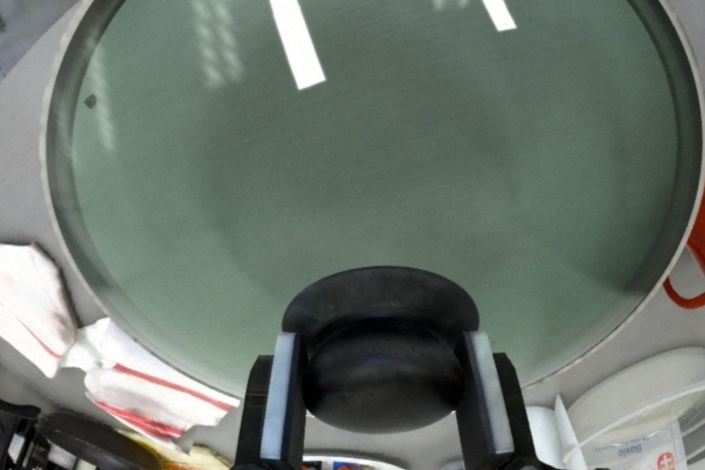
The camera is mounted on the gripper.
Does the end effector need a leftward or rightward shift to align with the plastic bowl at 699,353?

right

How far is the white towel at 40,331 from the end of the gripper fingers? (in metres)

0.38 m

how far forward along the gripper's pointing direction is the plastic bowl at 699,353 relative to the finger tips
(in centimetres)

8 cm

